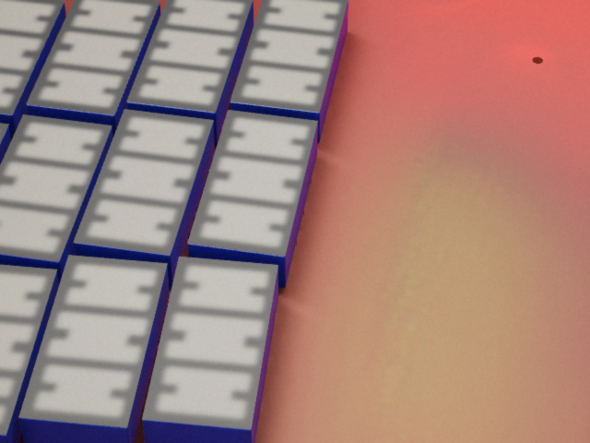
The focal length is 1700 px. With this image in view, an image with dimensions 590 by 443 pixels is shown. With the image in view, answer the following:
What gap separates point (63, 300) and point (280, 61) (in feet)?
0.282

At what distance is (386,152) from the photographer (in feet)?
1.244

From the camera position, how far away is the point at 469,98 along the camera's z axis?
1.289ft

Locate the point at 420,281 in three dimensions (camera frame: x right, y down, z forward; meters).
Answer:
(0.026, 0.012, 0.350)

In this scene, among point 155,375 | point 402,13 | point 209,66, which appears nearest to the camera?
point 155,375

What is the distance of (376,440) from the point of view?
32.0cm

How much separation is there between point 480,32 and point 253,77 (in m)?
0.062

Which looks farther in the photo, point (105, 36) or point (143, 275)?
point (105, 36)

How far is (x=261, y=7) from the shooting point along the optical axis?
0.402 m

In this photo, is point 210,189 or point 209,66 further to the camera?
point 209,66

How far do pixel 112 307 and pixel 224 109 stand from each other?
7.0 cm

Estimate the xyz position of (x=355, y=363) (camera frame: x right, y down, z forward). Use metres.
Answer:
(0.012, 0.028, 0.334)

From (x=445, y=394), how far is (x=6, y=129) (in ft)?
0.374

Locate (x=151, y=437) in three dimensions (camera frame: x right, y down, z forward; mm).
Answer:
(-27, 40, 315)

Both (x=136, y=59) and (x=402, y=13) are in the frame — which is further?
(x=402, y=13)

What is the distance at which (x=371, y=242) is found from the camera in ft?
1.177

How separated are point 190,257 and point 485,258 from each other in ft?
0.205

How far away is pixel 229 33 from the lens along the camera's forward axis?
39.4cm

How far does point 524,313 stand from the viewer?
0.344 metres

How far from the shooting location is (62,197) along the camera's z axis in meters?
0.354

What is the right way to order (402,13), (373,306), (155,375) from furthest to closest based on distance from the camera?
1. (402,13)
2. (373,306)
3. (155,375)

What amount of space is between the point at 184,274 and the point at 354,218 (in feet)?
0.146

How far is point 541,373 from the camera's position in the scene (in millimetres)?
333
